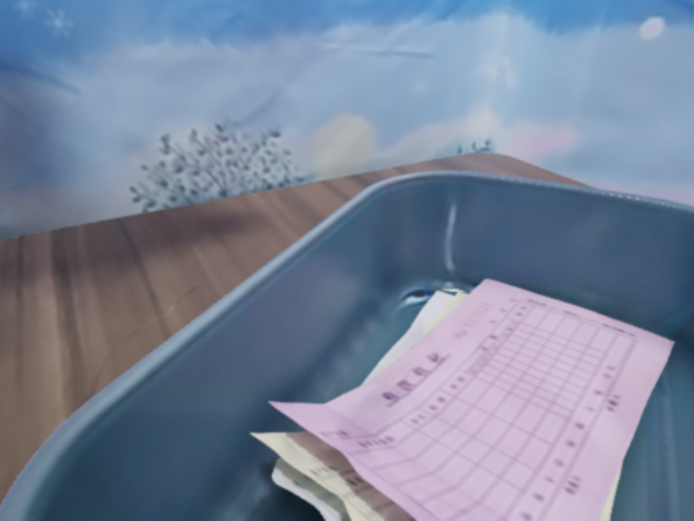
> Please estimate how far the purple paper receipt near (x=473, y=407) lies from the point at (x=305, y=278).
78 mm.
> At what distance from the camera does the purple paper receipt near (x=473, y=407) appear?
188 mm.
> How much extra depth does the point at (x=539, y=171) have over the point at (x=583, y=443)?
278 mm.
